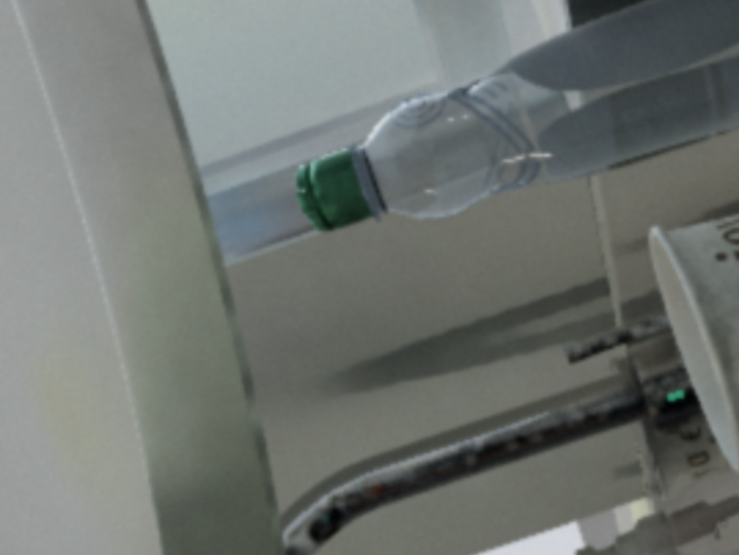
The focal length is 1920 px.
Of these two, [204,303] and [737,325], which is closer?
[204,303]

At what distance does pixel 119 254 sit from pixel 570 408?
96.7cm

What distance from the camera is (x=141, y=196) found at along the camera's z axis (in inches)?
3.20

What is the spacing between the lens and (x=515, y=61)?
0.756 meters

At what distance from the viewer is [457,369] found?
1.145 meters

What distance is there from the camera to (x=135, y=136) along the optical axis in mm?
80

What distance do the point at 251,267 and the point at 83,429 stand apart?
816 millimetres

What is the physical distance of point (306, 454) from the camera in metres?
1.198

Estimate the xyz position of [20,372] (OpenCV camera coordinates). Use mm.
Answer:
(-25, 7, 137)

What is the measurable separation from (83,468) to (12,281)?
0.045 ft

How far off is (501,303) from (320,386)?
117mm

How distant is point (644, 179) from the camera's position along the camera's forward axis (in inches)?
37.01

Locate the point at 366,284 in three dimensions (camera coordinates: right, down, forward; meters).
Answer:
(-0.002, 0.004, 1.001)

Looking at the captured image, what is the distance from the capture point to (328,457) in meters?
1.214

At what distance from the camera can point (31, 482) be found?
14.2cm
